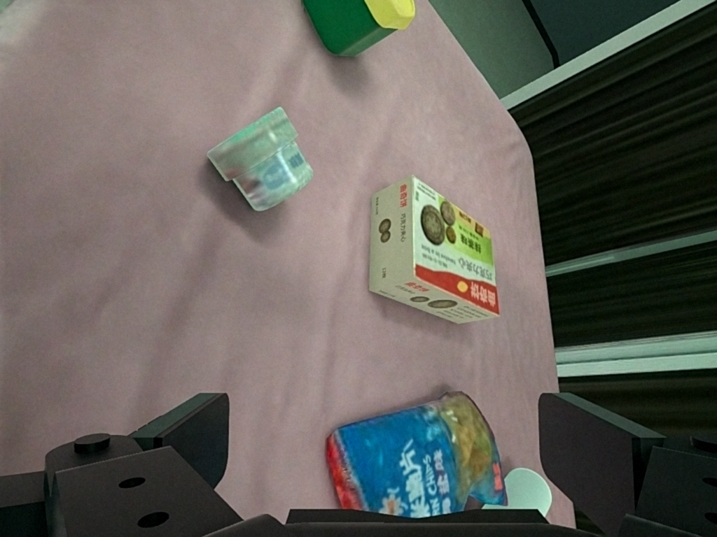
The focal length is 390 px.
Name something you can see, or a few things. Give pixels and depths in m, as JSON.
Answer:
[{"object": "small translucent tub", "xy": [287, 162], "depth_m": 0.240}, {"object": "blue snack bag", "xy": [433, 461], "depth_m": 0.301}]

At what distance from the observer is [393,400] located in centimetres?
32.9

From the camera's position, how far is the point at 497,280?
0.55 m

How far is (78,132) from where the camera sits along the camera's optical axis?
0.20 metres

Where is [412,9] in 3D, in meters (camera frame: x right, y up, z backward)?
(0.051, 0.248, -0.374)

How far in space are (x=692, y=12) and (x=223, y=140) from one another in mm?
1385

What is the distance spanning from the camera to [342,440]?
272mm

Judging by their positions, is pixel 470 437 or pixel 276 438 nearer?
pixel 276 438

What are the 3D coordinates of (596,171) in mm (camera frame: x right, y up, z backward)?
(694, 282, -1142)

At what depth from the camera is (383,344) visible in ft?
1.11

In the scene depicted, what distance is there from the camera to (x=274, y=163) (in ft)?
0.78

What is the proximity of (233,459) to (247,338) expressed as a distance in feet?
0.23

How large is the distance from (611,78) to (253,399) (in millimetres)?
1382

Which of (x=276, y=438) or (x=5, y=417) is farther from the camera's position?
(x=276, y=438)

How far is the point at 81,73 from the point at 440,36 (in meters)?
0.56

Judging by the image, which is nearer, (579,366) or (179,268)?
(179,268)

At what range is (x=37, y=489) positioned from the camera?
60mm

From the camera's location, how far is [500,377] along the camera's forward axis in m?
0.48
